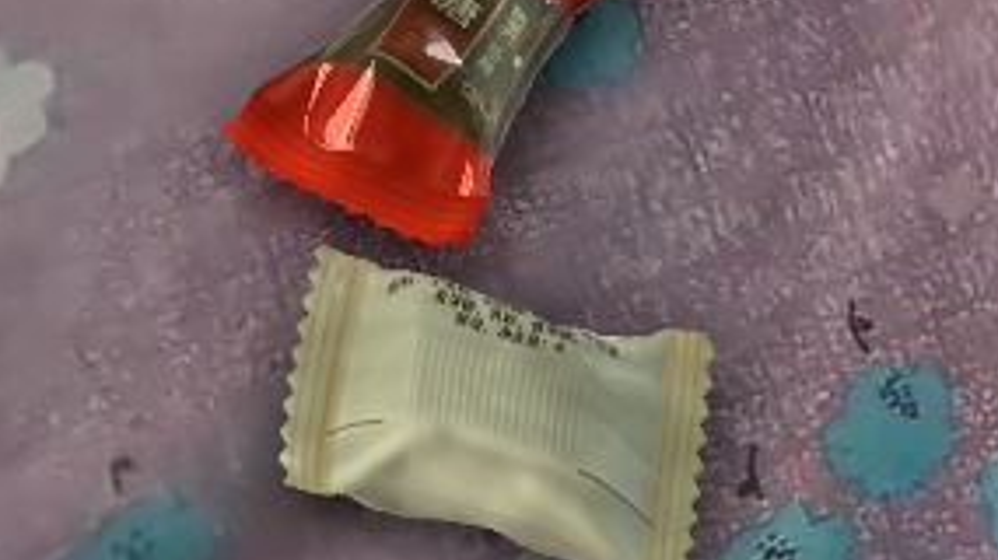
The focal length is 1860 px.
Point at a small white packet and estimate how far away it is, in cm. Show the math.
Position in the image: (544, 467)
Edges: (294, 368), (703, 466)
Size in pixels = √((703 − 294)² + (466 − 368)²) = 421 px
Physical size ≈ 5.5 cm
Distance from the camera = focal length × physical size ÷ size in pixels = 1860 × 5.5 ÷ 421 = 24.3 cm
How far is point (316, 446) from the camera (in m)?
0.237
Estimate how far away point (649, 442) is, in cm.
24.2
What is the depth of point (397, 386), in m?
0.238
